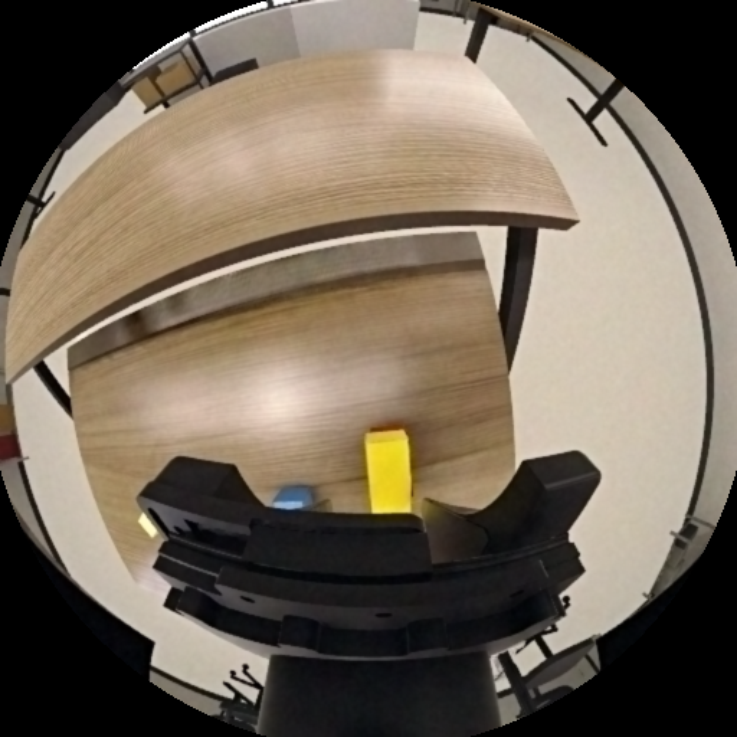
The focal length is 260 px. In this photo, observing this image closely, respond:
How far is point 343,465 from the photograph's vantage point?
0.760 ft

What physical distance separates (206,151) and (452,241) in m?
0.226

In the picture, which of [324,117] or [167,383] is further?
[167,383]

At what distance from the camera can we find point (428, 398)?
232 mm

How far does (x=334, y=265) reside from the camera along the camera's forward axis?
23.2 centimetres

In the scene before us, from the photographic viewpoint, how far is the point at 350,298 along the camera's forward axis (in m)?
0.232

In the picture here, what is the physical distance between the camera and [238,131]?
9.9 cm

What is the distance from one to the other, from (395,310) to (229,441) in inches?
8.09

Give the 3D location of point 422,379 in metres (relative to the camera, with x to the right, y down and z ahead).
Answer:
(0.048, 0.010, 0.232)

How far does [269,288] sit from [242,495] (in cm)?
21.8

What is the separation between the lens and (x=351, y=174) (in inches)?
3.91

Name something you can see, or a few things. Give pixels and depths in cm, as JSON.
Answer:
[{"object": "yellow block", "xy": [395, 455], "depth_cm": 17.3}]

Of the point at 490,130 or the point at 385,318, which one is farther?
the point at 385,318

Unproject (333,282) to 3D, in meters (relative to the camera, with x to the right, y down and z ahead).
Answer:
(-0.032, -0.079, 0.233)

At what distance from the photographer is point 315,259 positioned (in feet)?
0.761

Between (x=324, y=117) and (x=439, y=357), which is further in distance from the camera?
(x=439, y=357)

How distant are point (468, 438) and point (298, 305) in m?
0.202

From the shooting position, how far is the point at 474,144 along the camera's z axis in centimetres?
10.0
